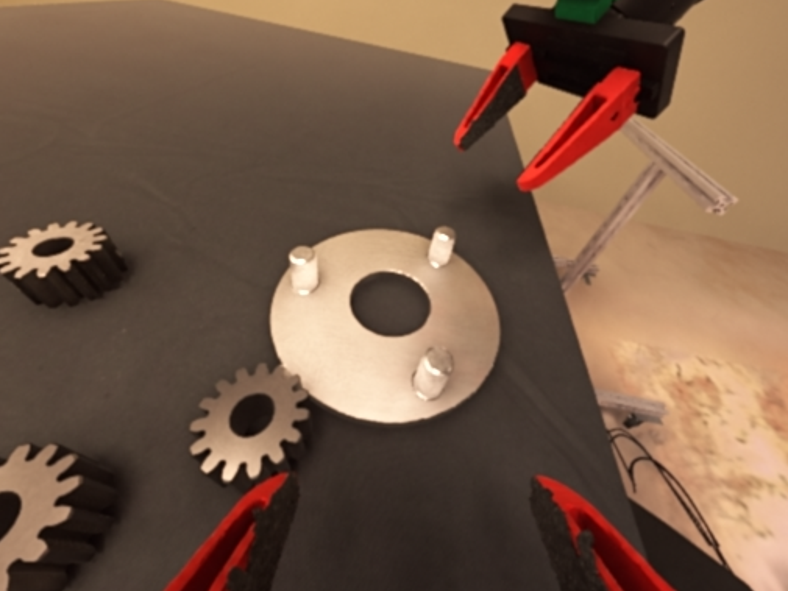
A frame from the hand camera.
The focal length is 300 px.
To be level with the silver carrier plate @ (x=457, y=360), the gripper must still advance 9.0 centimeters.
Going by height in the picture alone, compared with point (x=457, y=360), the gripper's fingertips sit lower.
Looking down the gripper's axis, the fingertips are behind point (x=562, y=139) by 10.4 centimeters.
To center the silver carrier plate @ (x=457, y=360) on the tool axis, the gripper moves 2.6 centimeters to the right and 0.1 centimeters up.
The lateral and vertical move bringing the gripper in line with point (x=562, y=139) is 8.8 centimeters to the right and 12.5 centimeters up.
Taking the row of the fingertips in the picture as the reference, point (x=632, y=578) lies below it.
